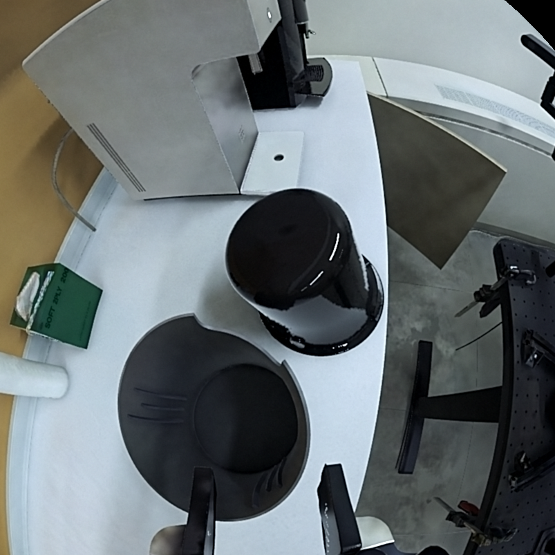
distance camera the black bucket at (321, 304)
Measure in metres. The black bucket at (321, 304) sits 0.242m from the camera.
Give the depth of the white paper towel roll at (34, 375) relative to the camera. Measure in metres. The white paper towel roll at (34, 375) lies at roughly 0.286m from the camera.
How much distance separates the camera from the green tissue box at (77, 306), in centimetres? Seen from the camera, the green tissue box at (77, 306) lies at a depth of 36.6cm.
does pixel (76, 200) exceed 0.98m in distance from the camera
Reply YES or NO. NO.
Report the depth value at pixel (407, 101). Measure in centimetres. In camera coordinates, pixel (407, 101) has a depth of 78.7cm.
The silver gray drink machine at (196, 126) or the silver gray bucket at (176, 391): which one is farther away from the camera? When the silver gray drink machine at (196, 126) and the silver gray bucket at (176, 391) are compared by camera distance, the farther is the silver gray drink machine.
